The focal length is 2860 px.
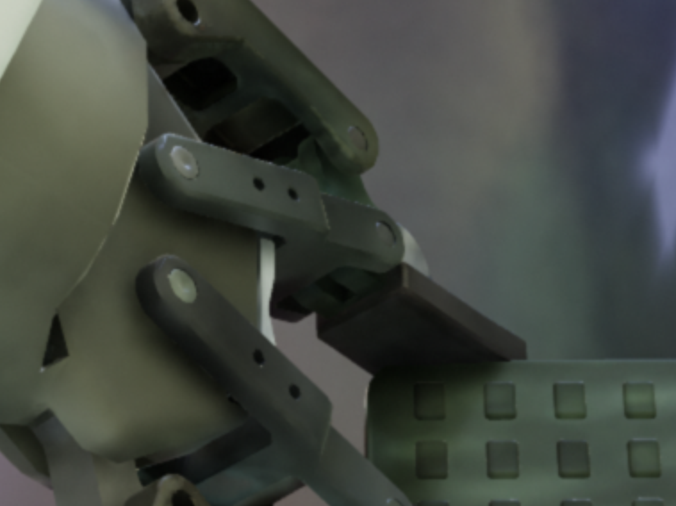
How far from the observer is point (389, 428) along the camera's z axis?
1.731 ft

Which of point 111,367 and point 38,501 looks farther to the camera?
point 38,501

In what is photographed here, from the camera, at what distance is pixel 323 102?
0.521 m

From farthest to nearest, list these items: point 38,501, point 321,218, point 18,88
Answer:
1. point 38,501
2. point 321,218
3. point 18,88

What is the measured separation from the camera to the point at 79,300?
0.446 metres

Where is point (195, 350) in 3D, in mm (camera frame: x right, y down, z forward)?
(-23, 15, 458)

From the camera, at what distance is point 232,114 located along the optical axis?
52.2cm

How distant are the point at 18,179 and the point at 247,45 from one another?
0.101 m

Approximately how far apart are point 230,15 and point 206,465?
0.084 metres

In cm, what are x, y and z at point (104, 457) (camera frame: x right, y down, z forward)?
(-3.6, 3.1, 44.4)

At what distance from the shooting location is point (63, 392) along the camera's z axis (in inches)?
17.27

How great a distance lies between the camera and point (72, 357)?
1.439 feet

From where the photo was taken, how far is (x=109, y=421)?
44.1cm

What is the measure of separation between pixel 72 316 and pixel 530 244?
33.2cm

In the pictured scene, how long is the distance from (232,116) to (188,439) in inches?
3.50

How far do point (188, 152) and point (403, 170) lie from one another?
0.987 feet

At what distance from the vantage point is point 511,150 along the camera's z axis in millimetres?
781

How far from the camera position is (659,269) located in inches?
29.97

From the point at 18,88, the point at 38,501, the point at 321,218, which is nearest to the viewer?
the point at 18,88

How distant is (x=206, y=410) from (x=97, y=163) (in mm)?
53

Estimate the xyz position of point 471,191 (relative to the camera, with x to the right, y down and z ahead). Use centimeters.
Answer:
(3.6, -1.7, 77.1)
